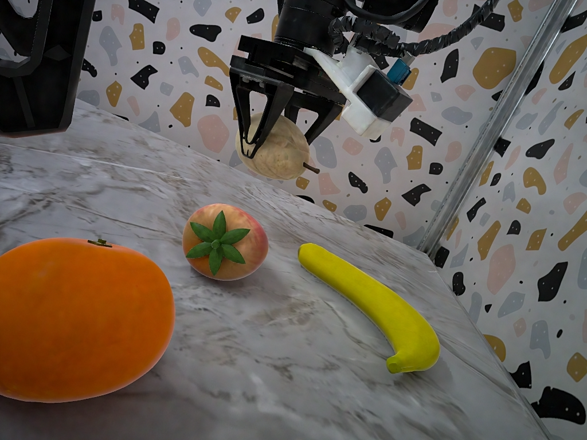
Query: Need depth of the cream colored pear at column 277, row 162 from the camera.
1: 62 cm
2: 37 cm
Result: 2
Query: how wide is the red fruit at column 237, row 250, more than 2.5 cm?
1: Yes
2: No
Result: 1
Query: Using depth, how far is the cream colored pear at column 277, row 162 from the red fruit at column 237, row 250?
1: 13 cm
2: 40 cm
3: 23 cm
4: 7 cm
Result: 1
Query: In this picture, how far from the camera is the large orange at column 57, row 290?
1: 8 cm
2: 13 cm
Result: 2
